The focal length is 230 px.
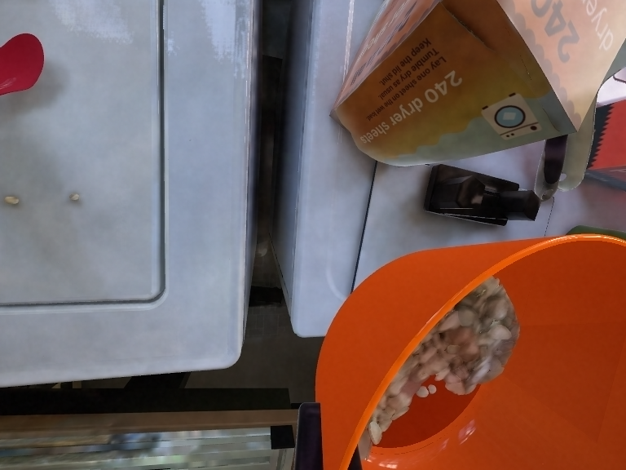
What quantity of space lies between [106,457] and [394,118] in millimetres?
537

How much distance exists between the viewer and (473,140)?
0.582 feet

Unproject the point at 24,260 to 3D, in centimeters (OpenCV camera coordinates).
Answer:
(-27.7, 2.5, 22.2)

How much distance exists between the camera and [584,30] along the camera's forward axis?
12.3 cm

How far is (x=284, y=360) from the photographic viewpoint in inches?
50.46

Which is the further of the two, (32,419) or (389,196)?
(32,419)

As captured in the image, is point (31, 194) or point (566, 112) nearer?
point (566, 112)

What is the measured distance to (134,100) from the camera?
0.227 meters

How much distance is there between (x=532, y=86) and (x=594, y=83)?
1.57 inches

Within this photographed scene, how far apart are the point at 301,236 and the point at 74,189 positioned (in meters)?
0.227

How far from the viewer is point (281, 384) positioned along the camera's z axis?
1.295 m

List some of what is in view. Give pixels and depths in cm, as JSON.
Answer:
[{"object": "hand brush", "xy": [548, 180], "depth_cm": 31.7}]

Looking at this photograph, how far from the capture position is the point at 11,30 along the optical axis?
0.198 metres

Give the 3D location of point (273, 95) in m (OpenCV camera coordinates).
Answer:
(-0.188, -0.659, 1.101)

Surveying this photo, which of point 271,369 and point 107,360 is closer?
point 107,360

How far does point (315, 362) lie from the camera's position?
52.14 inches

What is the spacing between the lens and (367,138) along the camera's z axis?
23.3 cm

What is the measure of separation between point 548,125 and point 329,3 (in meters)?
0.251
